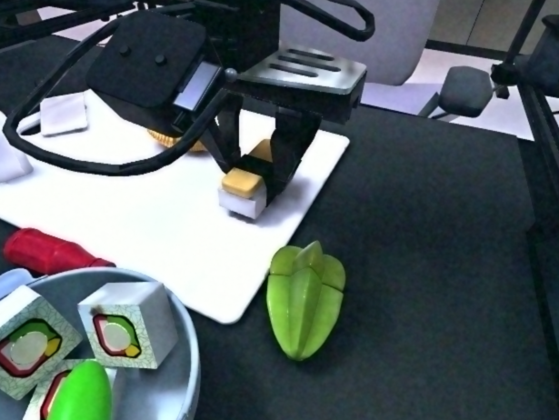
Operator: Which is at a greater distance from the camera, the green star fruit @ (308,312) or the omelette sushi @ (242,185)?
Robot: omelette sushi
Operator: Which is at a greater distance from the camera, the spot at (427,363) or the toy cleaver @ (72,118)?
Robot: toy cleaver @ (72,118)
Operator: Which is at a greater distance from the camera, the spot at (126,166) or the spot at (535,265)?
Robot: spot at (535,265)
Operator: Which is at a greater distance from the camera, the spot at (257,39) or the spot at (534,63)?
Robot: spot at (534,63)
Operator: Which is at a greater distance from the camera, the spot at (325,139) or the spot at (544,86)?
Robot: spot at (544,86)
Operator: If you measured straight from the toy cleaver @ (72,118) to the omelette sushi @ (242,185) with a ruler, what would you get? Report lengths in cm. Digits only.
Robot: 26.8
